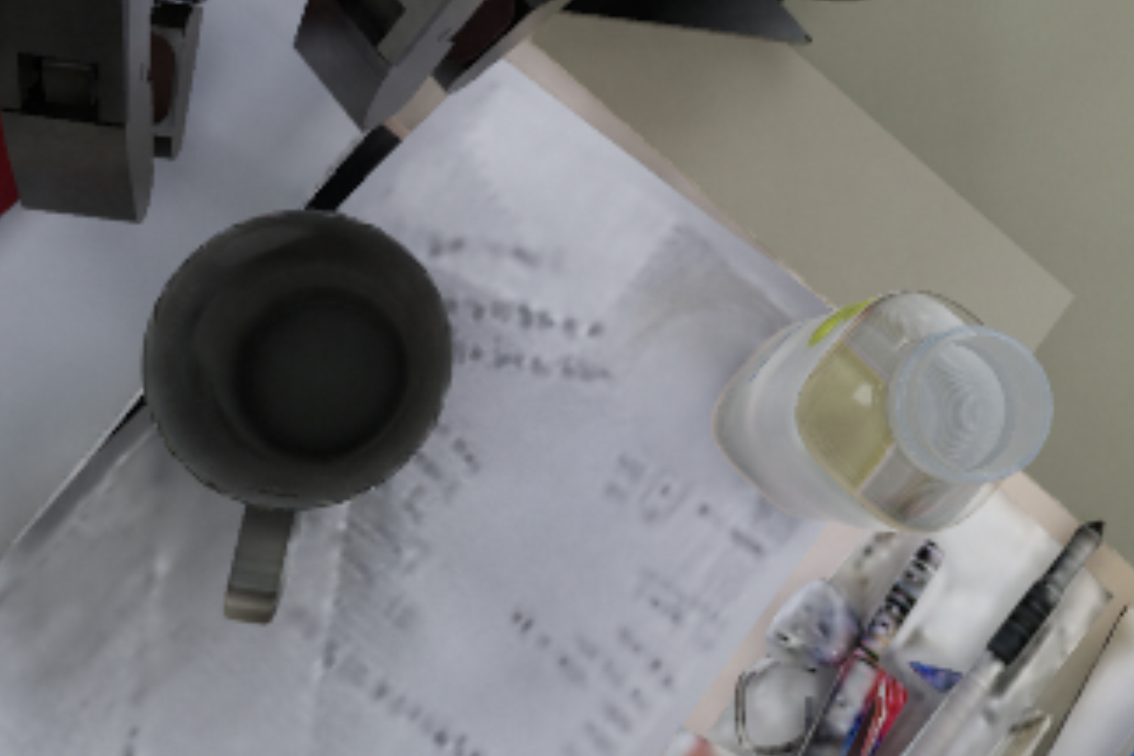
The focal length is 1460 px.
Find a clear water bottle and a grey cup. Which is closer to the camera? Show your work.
Clear water bottle: at (789, 404), depth ≈ 43.2 cm
Grey cup: at (327, 316), depth ≈ 51.2 cm
Compare the depths: 43.2 < 51.2
Closer: clear water bottle
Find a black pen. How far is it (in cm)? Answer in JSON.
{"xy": [988, 666], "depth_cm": 53.5}
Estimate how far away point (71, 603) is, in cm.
48.0
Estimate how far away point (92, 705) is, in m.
0.476
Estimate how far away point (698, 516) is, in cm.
53.4
